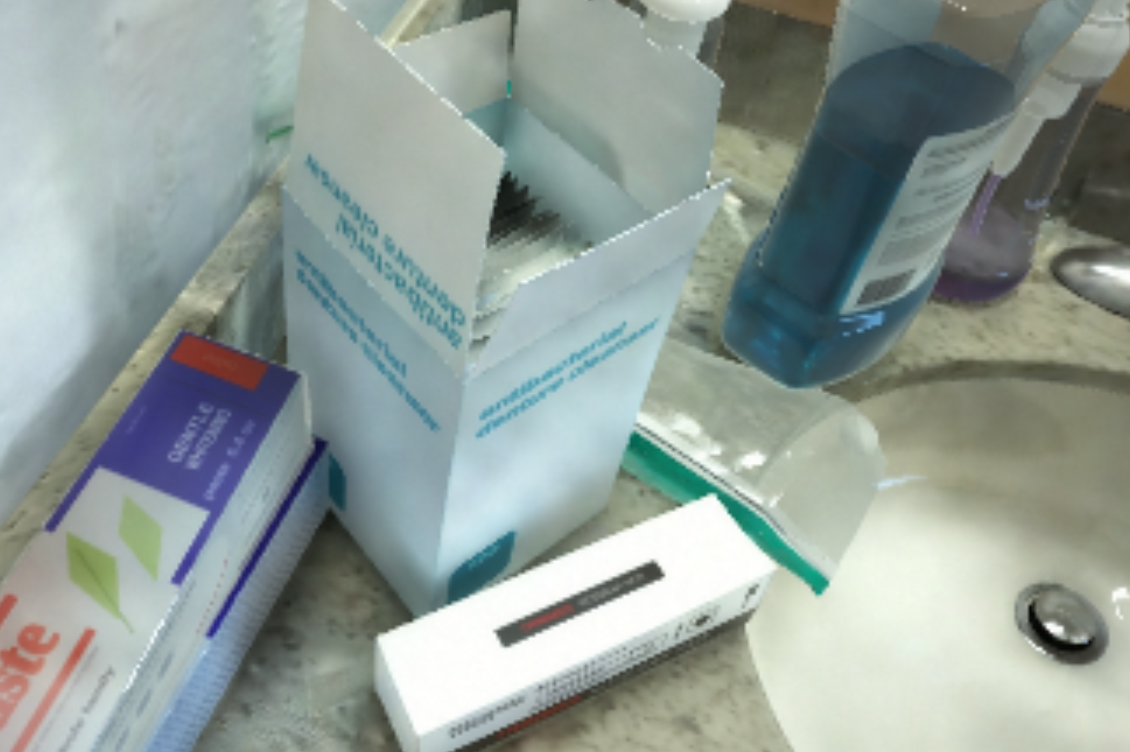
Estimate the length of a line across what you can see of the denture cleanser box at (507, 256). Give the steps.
Physical span ≈ 21.8 cm
Edges: (499, 10), (518, 569)
Span in the image = √((518 − 499)² + (569 − 10)²) = 559 px
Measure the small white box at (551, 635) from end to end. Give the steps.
Physical span ≈ 15.8 cm
Edges: (387, 713), (751, 541)
Span in the image = √((751 − 387)² + (713 − 541)²) = 403 px
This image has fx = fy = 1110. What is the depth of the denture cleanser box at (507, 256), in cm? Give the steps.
Distance from the camera = focal length × physical span ÷ span in the image = 1110 × 21.8 ÷ 559 = 43.3 cm
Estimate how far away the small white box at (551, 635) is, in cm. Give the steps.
Distance from the camera = focal length × physical span ÷ span in the image = 1110 × 15.8 ÷ 403 = 43.5 cm
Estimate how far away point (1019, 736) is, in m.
0.592
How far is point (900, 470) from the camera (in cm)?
66.1
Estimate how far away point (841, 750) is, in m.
0.564
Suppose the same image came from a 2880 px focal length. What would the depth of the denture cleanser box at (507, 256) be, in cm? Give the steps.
Distance from the camera = focal length × physical span ÷ span in the image = 2880 × 21.8 ÷ 559 = 112.3 cm
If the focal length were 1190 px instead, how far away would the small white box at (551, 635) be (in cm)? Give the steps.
Distance from the camera = focal length × physical span ÷ span in the image = 1190 × 15.8 ÷ 403 = 46.7 cm
